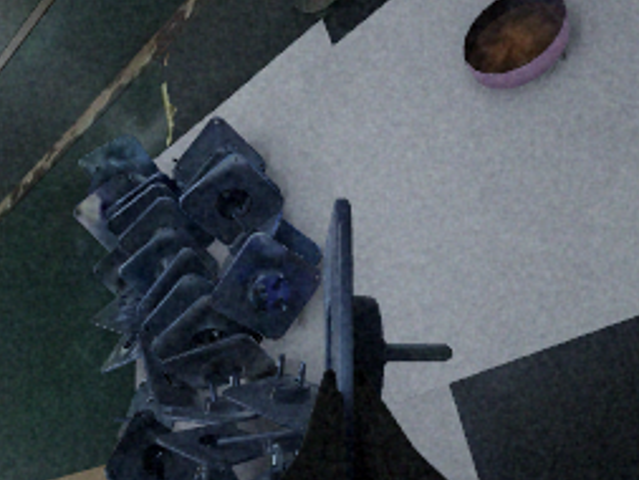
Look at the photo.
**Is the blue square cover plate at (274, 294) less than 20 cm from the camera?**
no

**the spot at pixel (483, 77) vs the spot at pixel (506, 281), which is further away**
the spot at pixel (483, 77)

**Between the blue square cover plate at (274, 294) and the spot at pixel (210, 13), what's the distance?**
40.3 cm

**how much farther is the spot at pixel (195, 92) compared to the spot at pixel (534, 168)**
25.4 cm

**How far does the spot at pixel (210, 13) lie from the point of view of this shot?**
58.5 cm

